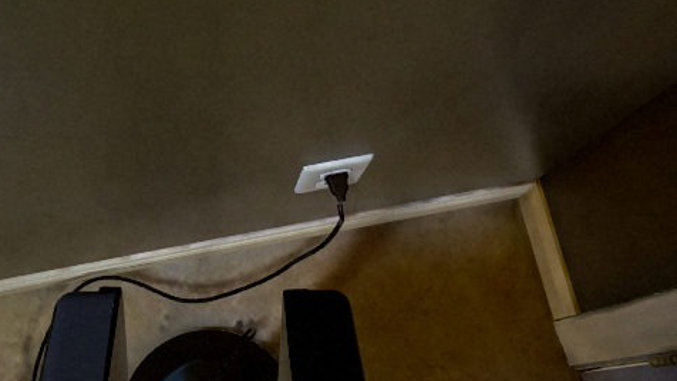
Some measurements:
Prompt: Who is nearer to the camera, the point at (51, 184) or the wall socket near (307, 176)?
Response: The point at (51, 184), I think.

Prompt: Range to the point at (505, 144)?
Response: Maybe 43.7 in.

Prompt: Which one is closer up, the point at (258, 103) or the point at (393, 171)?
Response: The point at (258, 103) is nearer the lens.

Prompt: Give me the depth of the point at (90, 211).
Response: It's 38.7 in away.

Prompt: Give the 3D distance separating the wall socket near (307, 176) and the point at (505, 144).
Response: About 8.7 in, straight-line.

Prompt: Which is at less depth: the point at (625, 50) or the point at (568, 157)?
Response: Closer: the point at (625, 50)

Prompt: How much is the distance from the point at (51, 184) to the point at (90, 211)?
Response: Roughly 5.5 in in a straight line.

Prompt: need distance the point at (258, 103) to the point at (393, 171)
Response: Approximately 15.5 in.

